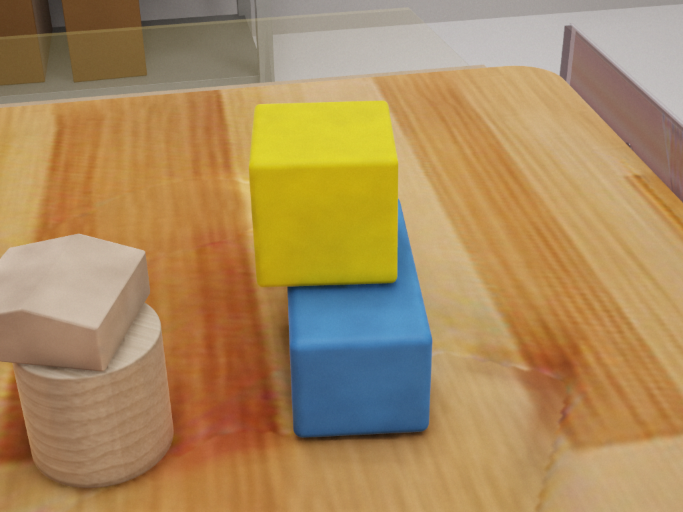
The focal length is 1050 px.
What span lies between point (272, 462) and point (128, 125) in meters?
0.186

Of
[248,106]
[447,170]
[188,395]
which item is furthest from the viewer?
[248,106]

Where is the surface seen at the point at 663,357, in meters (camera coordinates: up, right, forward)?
(-0.025, 0.078, 0.256)

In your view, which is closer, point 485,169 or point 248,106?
point 485,169

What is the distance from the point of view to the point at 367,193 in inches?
8.74

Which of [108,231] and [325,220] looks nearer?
[325,220]

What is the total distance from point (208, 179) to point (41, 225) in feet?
0.181

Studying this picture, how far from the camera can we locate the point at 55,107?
39.1 cm

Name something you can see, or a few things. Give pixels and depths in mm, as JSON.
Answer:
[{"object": "beige block", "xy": [55, 318], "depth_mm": 200}, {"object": "blue rectangular block", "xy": [336, 359], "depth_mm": 219}, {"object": "yellow cube block", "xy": [301, 164], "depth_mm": 218}, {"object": "beige wooden cylinder", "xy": [100, 431], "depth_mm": 211}]

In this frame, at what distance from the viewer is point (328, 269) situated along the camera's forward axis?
231 mm

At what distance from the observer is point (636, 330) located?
265 mm

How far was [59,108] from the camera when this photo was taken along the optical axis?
1.280 ft

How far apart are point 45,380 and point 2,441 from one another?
36 mm

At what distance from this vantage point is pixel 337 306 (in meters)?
0.228

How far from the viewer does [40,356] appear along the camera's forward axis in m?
0.205

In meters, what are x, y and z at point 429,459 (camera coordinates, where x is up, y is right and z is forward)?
(-0.043, 0.019, 0.226)

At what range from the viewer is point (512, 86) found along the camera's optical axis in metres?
0.404

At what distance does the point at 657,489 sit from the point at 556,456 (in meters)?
0.022
